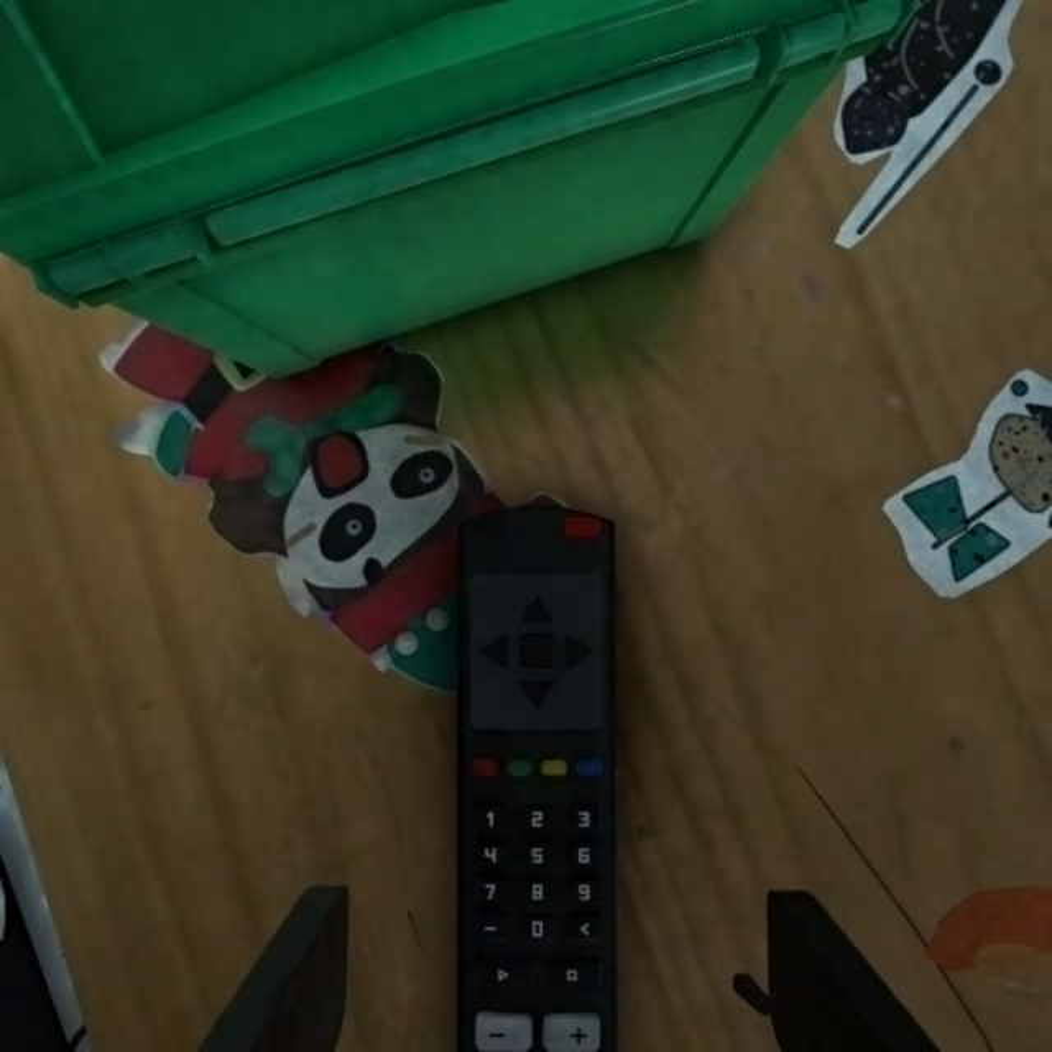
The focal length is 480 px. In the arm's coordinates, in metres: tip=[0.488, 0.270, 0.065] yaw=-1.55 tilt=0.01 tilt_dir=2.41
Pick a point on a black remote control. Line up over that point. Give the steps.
Black remote control: at (558, 600)
Going straight down, the gripper lands at: (543, 829)
Gap right in the picture ≈ 0.003 m
Gap up in the picture ≈ 0.051 m
Picture right, in the arm's axes = (cos(yaw), sin(yaw)) = (cos(-1.55), sin(-1.55)) = (0.021, -1.000)
Picture up, in the arm's axes = (-sin(yaw), cos(yaw)) = (1.000, 0.021)
Move = gap right × picture right + gap up × picture up = 0.003 × (0.021, -1.000) + 0.051 × (1.000, 0.021) = (0.051, -0.002) m
Goal = tip + move = (0.488, 0.270) + (0.051, -0.002) = (0.539, 0.268) m
Distance to move = √(0.051² + (-0.002)²) = 0.051 m
Lined up already (within 0.02 m)? 0.051 ≥ 0.02, so no
